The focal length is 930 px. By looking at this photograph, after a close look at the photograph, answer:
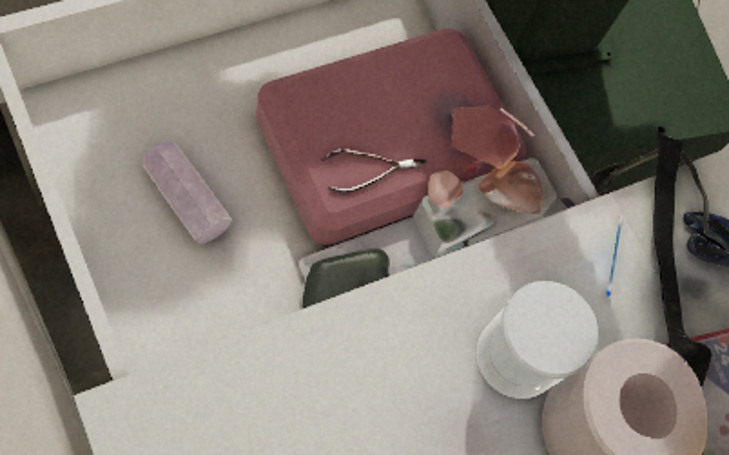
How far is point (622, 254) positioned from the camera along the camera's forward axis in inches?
32.41

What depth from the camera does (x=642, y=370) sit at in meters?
0.674

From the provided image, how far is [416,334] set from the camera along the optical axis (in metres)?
0.764

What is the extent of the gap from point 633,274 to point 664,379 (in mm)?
160

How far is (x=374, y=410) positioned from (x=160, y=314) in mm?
228

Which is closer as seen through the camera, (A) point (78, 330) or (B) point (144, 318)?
(B) point (144, 318)

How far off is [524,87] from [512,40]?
1.558 feet

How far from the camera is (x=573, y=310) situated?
699 mm

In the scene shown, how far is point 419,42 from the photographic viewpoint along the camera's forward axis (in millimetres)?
928

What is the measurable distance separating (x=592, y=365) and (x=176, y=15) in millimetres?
518

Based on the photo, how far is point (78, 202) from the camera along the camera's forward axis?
87.0cm

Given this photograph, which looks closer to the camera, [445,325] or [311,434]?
[311,434]

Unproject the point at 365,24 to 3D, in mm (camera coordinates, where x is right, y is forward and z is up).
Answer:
(1, 998, 218)

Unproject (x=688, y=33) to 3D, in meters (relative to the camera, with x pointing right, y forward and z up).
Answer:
(0.506, 1.436, 0.303)

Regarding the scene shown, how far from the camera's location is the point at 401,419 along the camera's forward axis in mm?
735

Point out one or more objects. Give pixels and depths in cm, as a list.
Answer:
- black belt [666,167]: 85.8 cm
- pale pink roll [597,443]: 65.2 cm
- silver metal nippers [408,162]: 86.9 cm

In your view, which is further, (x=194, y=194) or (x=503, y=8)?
(x=503, y=8)

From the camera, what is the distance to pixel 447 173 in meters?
0.867
